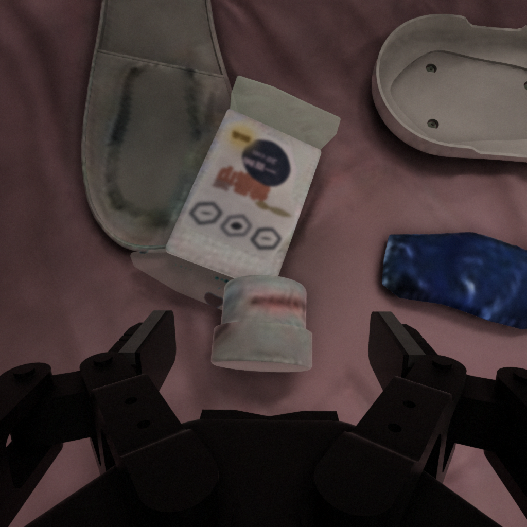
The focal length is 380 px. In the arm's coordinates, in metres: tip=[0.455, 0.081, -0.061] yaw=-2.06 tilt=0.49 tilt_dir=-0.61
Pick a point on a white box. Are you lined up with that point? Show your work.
White box: pixel (249, 159)
Where the gripper would land: (267, 333)
Gap right in the picture: about -0.011 m
Gap up in the picture: about 0.114 m
Picture right, in the arm's axes = (cos(yaw), sin(yaw)) = (cos(-2.06), sin(-2.06)) = (-0.470, -0.883)
Picture up, in the arm's axes = (-sin(yaw), cos(yaw)) = (0.883, -0.470)
Move = gap right * picture right + gap up * picture up = -0.011 * (-0.470, -0.883) + 0.114 * (0.883, -0.470) = (0.106, -0.044) m
Goal = tip + move = (0.455, 0.081) + (0.106, -0.044) = (0.561, 0.037) m
Length of the move = sqrt(0.106^2 + (-0.044)^2) = 0.115 m
Lined up (within 0.02 m)? 0.115 >= 0.02, so no
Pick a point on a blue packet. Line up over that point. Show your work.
Blue packet: pixel (491, 286)
Where the gripper would land: (267, 333)
Gap right in the picture: about 0.140 m
Gap up in the picture: about 0.031 m
Picture right, in the arm's axes = (cos(yaw), sin(yaw)) = (cos(-2.06), sin(-2.06)) = (-0.470, -0.883)
Picture up, in the arm's axes = (-sin(yaw), cos(yaw)) = (0.883, -0.470)
Move = gap right * picture right + gap up * picture up = 0.140 * (-0.470, -0.883) + 0.031 * (0.883, -0.470) = (-0.038, -0.138) m
Goal = tip + move = (0.455, 0.081) + (-0.038, -0.138) = (0.417, -0.057) m
Length of the move = sqrt((-0.038)^2 + (-0.138)^2) = 0.143 m
Lined up to begin with (within 0.02 m)? 0.143 >= 0.02, so no
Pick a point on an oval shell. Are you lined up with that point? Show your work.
Oval shell: pixel (485, 61)
Where the gripper would land: (267, 333)
Gap right in the picture: about 0.169 m
Gap up in the picture: about 0.210 m
Picture right, in the arm's axes = (cos(yaw), sin(yaw)) = (cos(-2.06), sin(-2.06)) = (-0.470, -0.883)
Picture up, in the arm's axes = (-sin(yaw), cos(yaw)) = (0.883, -0.470)
Move = gap right * picture right + gap up * picture up = 0.169 * (-0.470, -0.883) + 0.210 * (0.883, -0.470) = (0.106, -0.248) m
Goal = tip + move = (0.455, 0.081) + (0.106, -0.248) = (0.561, -0.167) m
Length of the move = sqrt(0.106^2 + (-0.248)^2) = 0.270 m
Lined up (within 0.02 m)? 0.270 >= 0.02, so no
